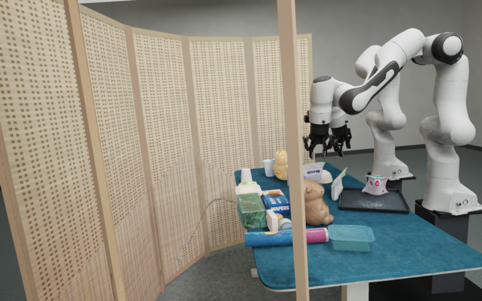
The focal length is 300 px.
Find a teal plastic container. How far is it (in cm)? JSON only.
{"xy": [360, 246], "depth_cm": 99.6}
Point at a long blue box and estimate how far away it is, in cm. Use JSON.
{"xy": [269, 237], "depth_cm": 107.0}
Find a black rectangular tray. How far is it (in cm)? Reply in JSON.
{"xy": [360, 203], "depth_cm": 140.5}
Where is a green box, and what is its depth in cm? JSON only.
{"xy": [255, 210], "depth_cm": 123.4}
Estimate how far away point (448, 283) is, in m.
1.30
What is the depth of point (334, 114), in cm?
140.2
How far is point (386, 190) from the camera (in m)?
1.53
